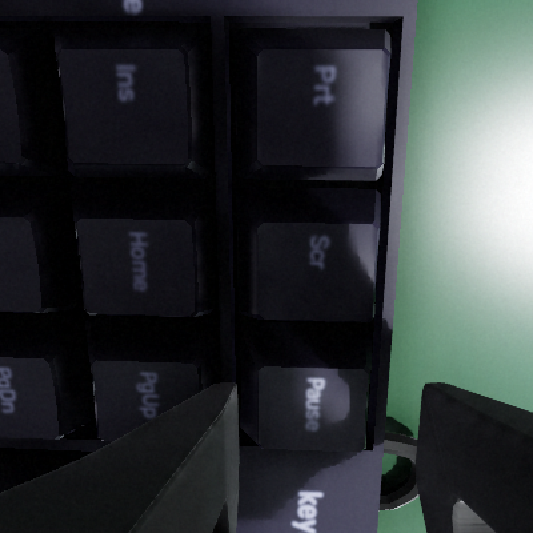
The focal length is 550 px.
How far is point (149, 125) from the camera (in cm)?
6.3
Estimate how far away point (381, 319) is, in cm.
7.5
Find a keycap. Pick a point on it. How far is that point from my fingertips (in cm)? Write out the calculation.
Where the fingertips would meet: at (328, 427), depth ≈ 7.2 cm
Keycap: at (309, 412), depth ≈ 7.3 cm
Forward = object depth − fingertip depth = 7.3 − 7.2 = 0.1 cm
Right of the fingertips ≈ -0.2 cm
Down from the fingertips ≈ -0.2 cm
Straight-line distance = √(forward² + right² + down²) = √(0.1² + (-0.2)² + (-0.2)²) = 0.3 cm
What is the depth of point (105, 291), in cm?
7.0
